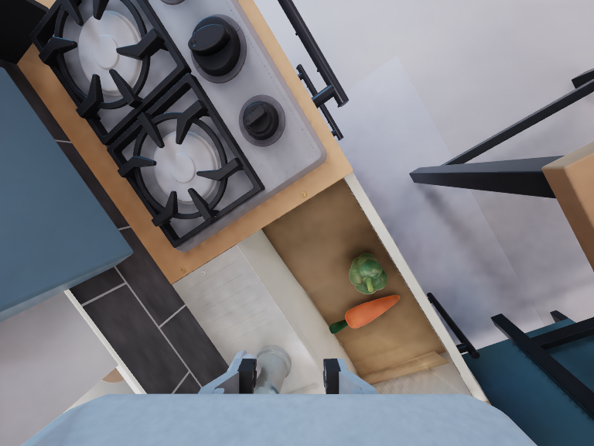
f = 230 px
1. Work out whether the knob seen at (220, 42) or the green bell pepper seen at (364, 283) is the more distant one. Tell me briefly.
The green bell pepper is the more distant one.
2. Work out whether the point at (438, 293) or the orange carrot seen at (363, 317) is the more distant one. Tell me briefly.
The point at (438, 293) is the more distant one.
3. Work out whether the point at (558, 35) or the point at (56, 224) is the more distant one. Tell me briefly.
The point at (558, 35) is the more distant one.
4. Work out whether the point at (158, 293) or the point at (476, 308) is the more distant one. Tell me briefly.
The point at (476, 308) is the more distant one.
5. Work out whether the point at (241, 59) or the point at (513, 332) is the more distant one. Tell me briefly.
The point at (513, 332) is the more distant one.
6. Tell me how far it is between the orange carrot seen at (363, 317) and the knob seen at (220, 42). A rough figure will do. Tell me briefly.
The distance is about 38cm.
